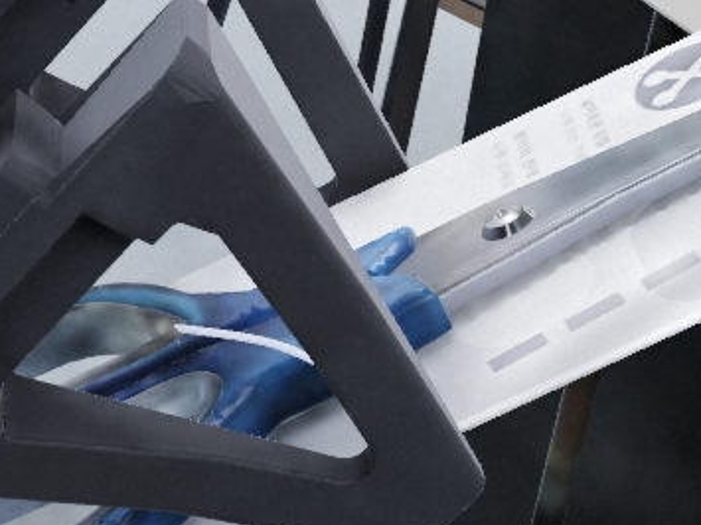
<question>What distance is point x=273, y=229 from the camera at in centimeters? Just the number.</question>
<answer>32.8</answer>
<question>What distance is point x=330, y=283 from the camera at in centimeters? Just the number.</question>
<answer>33.7</answer>
<question>What distance is point x=470, y=184 from the camera at in centimeters? Just the number.</question>
<answer>41.2</answer>
<question>What distance is point x=443, y=208 from the camera at in centimeters? Just the number.</question>
<answer>41.0</answer>
